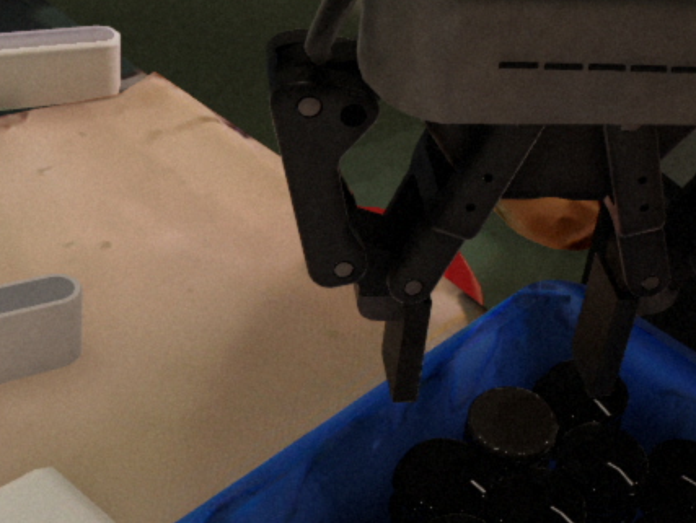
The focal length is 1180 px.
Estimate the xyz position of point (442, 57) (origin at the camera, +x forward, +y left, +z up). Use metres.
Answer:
(0.167, -0.013, 0.029)

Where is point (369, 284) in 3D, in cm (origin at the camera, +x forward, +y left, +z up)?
(30.4, -0.6, -0.6)

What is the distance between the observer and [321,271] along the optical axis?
29.1 centimetres

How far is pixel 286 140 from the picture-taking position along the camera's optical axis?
267 mm

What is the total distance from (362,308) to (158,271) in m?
0.290

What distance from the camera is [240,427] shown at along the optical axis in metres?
0.513

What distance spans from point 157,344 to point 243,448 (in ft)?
0.235

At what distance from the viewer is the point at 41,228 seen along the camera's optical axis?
1.973ft

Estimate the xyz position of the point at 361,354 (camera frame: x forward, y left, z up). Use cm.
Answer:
(54.9, -0.7, -4.2)

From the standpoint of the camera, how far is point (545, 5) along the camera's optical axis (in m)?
0.162

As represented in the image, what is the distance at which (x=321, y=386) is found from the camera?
0.533 meters

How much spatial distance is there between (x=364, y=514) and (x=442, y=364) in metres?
0.066

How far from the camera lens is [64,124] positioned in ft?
2.191

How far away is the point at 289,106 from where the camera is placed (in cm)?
26.2

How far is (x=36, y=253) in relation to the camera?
1.929ft
